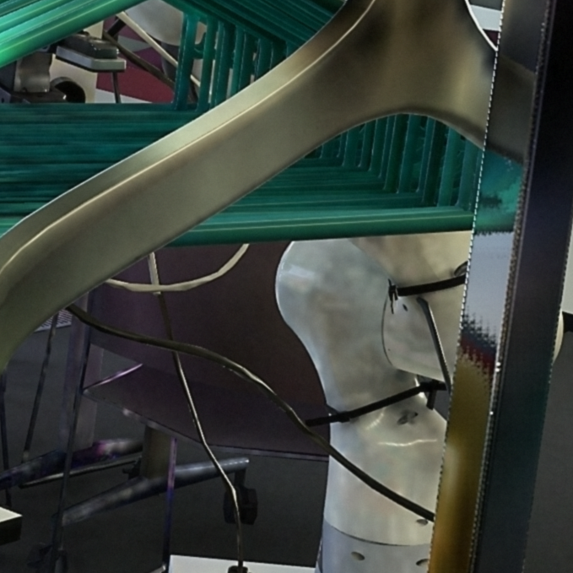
the spot at (x=397, y=128) vs the spot at (x=559, y=109) depth delta (inches):
11.9
greater camera distance (the spot at (x=352, y=132), the hanger at (x=408, y=19)):
spot at (x=352, y=132)
the spot at (x=489, y=273)/the spot at (x=278, y=194) closer to camera:
spot at (x=489, y=273)
the spot at (x=551, y=86) / the hanger at (x=408, y=19) distance (inches):
3.1
the spot at (x=507, y=124) distance from viewpoint (inches):
34.6
straight-line distance the spot at (x=489, y=273) to the spot at (x=507, y=124) (inches):
2.0
distance from the spot at (x=278, y=194) to the spot at (x=559, y=109) (inches):
11.2
Euclidean the spot at (x=397, y=128)–the spot at (x=352, y=132) (inches):
1.5
